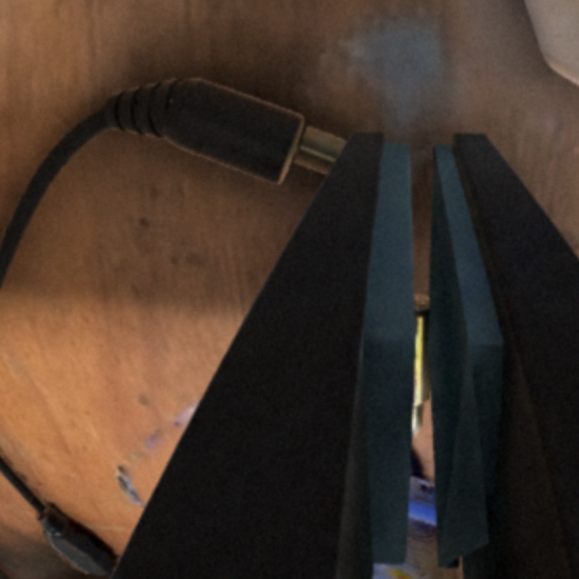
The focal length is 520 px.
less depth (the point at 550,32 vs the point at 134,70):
the point at 550,32
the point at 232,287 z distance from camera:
8.8 centimeters
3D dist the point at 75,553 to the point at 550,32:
19.6 centimeters
